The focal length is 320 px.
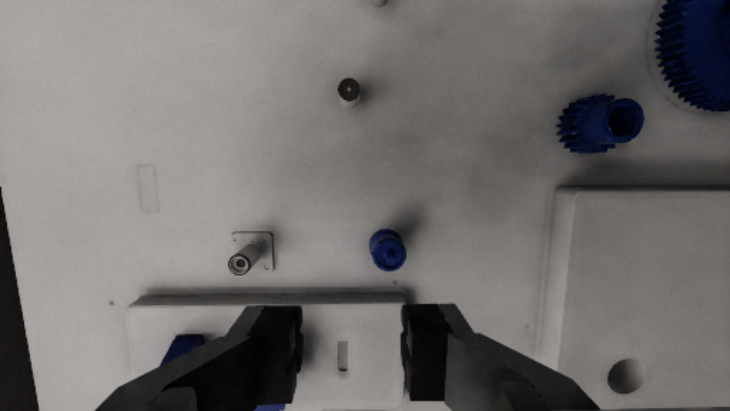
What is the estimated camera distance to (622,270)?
0.423 ft

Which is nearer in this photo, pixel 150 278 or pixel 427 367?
pixel 427 367

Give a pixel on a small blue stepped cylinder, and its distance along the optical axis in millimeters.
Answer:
(389, 254), 119 millimeters

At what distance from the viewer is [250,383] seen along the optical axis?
0.071 meters

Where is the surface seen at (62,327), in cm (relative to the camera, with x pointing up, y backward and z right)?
(-5.4, -13.9, -13.4)

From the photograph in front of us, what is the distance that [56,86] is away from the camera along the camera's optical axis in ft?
0.408

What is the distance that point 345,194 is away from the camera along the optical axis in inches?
5.30

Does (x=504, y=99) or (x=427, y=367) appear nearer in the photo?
(x=427, y=367)

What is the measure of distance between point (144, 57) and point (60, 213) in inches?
2.91

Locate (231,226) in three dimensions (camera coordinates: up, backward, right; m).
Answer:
(-0.009, -0.135, -0.057)

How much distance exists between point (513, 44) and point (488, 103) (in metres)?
0.025

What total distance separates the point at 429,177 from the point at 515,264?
56 mm

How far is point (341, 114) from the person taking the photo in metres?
0.129

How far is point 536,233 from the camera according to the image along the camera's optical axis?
0.459 feet

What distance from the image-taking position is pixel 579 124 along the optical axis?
0.402 feet

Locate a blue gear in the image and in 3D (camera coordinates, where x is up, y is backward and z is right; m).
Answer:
(596, 124), at (0.029, -0.115, 0.084)

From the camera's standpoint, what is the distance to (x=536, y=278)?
143 millimetres

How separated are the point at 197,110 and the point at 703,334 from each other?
232mm

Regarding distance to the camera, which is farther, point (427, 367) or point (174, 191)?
point (174, 191)
